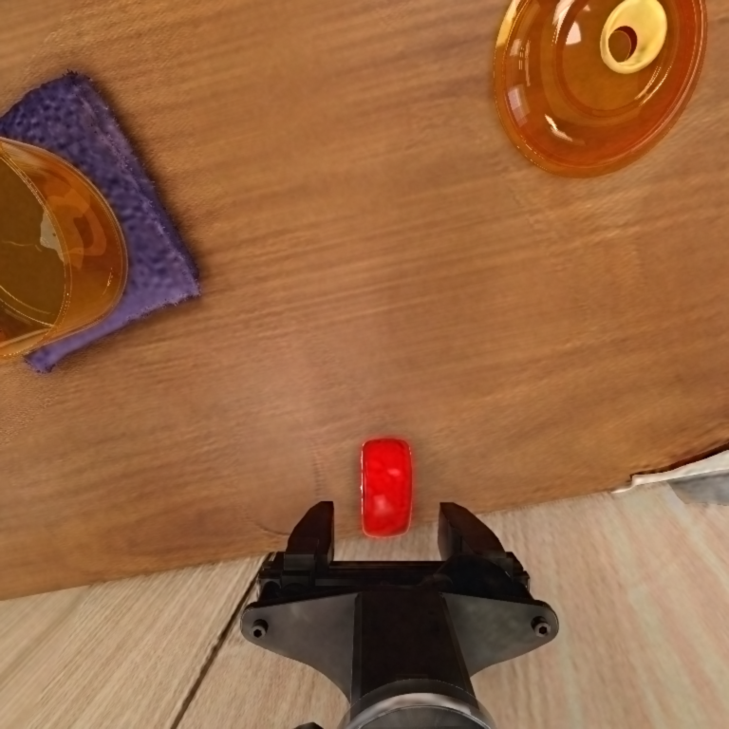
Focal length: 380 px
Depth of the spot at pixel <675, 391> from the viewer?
By my estimate, the spot at pixel <675, 391> is 212 mm from the camera.
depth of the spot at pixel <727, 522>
By my estimate, the spot at pixel <727, 522> is 195 mm from the camera.
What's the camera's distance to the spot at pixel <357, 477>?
By my estimate, the spot at pixel <357, 477> is 229 mm from the camera.
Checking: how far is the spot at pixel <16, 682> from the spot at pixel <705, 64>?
As the crow flies, the spot at pixel <16, 682> to the spot at pixel <705, 64> is 444 mm.
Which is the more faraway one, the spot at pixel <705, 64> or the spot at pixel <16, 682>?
Between the spot at pixel <705, 64> and the spot at pixel <16, 682>, the more distant from the lens is the spot at pixel <16, 682>.
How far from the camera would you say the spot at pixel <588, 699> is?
The scene depth at the spot at pixel <588, 699> is 140 mm.
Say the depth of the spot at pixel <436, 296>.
From the viewpoint of this photo, the spot at pixel <436, 296> is 195 mm away.
